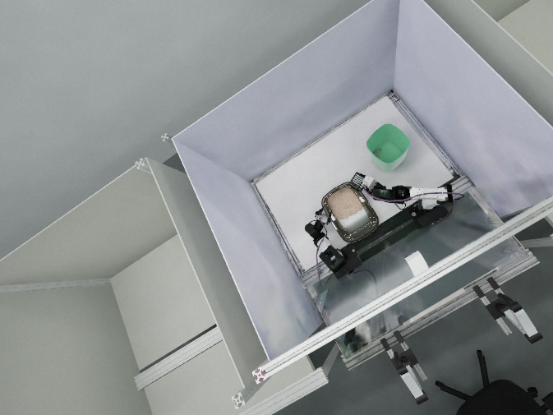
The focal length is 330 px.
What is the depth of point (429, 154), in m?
2.075
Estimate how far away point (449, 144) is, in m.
1.943
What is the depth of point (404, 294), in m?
1.035
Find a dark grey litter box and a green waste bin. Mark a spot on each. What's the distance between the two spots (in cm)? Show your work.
Dark grey litter box: at (355, 221), depth ≈ 210.2 cm
Green waste bin: at (394, 156), depth ≈ 213.0 cm
Difference in the image plane ≈ 49.4 cm
Depth difference = 213.0 − 210.2 = 2.8 cm
Straight-line distance = √(difference in the image plane² + depth difference²) = √(49.4² + 2.8²) = 49.5 cm
